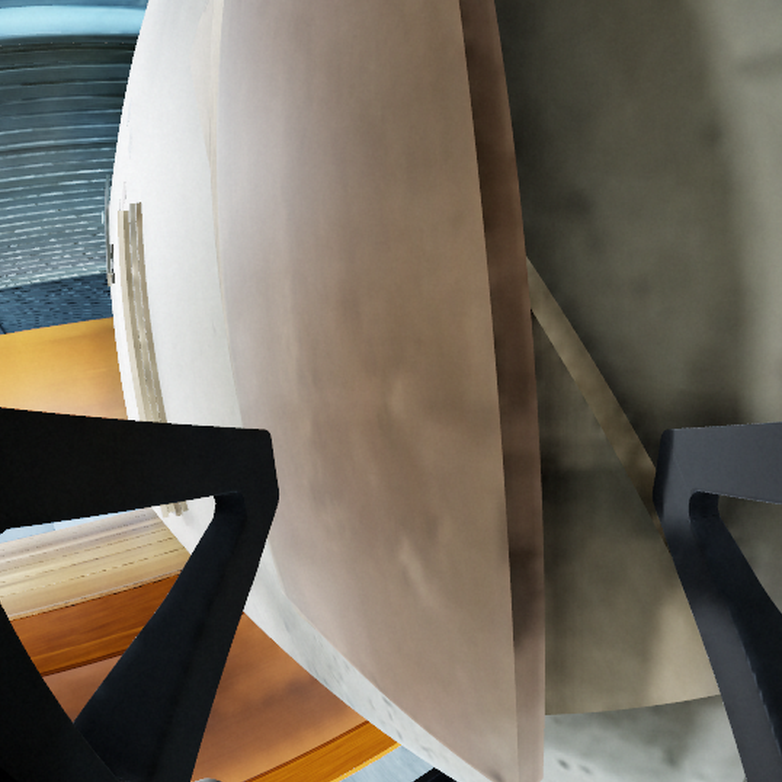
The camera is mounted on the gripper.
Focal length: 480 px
- pixel (196, 220) vert. offset from the tool axis, wrist cam: Up 7.7 cm
- pixel (387, 519) separation from fingertips: 3.8 cm
- pixel (337, 76) alignment move from the gripper axis: Left 3.1 cm, then up 8.3 cm
- gripper lateral delta to pixel (196, 220): Left 20.8 cm
- TCP to pixel (337, 76) along tool axis: 3.7 cm
